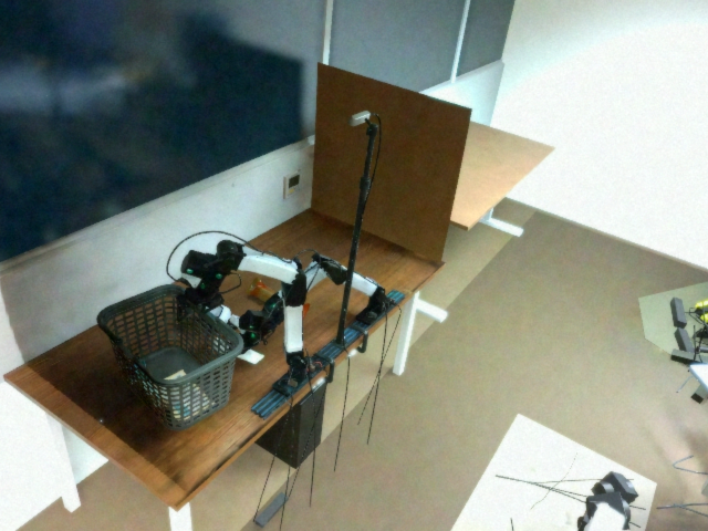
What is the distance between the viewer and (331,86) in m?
2.768

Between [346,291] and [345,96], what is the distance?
3.534ft

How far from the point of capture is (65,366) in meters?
2.058

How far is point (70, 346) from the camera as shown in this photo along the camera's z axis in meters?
2.140

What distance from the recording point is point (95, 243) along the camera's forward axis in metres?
2.104

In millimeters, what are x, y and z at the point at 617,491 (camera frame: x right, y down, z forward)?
(666, 571, 1494)

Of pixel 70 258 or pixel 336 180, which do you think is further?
pixel 336 180

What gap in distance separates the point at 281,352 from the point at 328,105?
1.250m

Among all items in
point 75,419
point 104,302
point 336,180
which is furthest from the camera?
point 336,180

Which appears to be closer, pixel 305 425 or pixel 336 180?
pixel 305 425

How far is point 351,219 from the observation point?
3065 mm

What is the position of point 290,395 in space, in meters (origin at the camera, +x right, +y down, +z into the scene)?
(-0.218, 0.445, 2.043)

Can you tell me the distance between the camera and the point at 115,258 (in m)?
2.205

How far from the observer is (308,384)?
2103 mm

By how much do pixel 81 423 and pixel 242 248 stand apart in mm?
766

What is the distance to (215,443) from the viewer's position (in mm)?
1855

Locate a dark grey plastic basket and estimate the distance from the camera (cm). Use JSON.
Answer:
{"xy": [178, 360], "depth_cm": 210.0}

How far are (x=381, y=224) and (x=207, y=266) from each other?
4.606 ft
